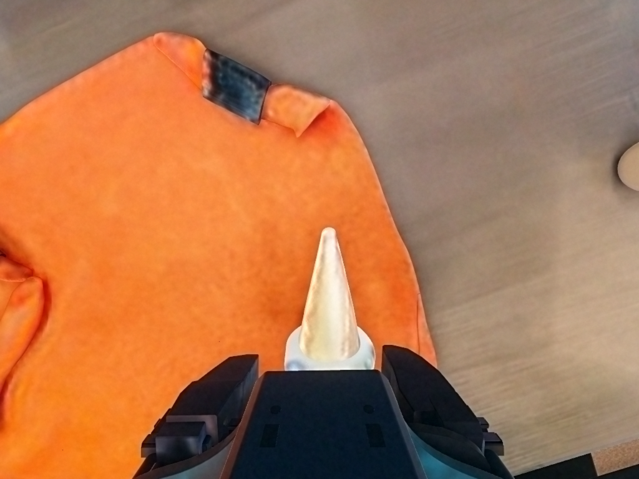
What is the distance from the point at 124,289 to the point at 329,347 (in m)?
0.119

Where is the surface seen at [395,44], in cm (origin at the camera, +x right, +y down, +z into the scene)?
(3.8, -9.9, 14.4)

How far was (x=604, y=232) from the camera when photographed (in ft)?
0.498

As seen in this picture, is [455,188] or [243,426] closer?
[243,426]

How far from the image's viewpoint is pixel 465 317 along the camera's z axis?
0.158 meters

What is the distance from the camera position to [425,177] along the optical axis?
151mm

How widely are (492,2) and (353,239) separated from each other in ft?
0.446

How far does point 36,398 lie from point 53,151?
139 mm

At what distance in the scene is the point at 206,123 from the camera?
0.146 metres

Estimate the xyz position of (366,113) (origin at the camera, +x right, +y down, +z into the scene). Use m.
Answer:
(0.024, -0.065, 0.148)

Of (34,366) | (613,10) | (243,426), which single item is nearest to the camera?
(243,426)

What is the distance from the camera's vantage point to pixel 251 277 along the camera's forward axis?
154 millimetres

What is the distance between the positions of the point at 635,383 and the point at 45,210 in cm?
33.8

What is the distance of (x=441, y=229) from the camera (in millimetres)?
153

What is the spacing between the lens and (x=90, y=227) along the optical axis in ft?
0.503

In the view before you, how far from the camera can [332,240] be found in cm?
11.3

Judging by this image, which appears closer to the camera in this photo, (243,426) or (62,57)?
(243,426)
